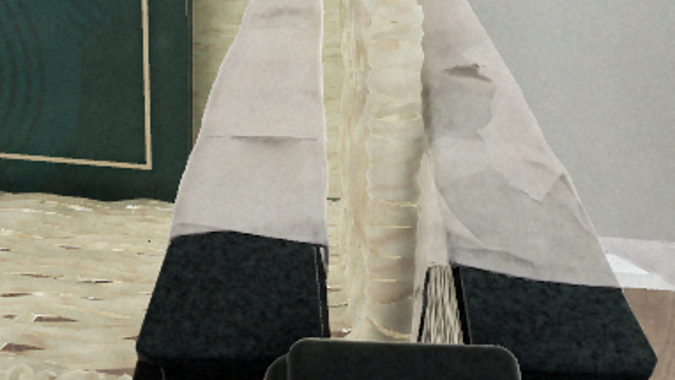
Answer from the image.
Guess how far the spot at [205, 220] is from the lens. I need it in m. roughly 0.078 m
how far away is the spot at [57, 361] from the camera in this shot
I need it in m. roughly 0.107 m
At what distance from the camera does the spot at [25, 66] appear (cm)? roughly 20.3 cm
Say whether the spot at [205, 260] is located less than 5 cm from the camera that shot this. no
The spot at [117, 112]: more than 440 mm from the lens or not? no
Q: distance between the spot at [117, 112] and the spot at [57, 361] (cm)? roughly 11.2 cm
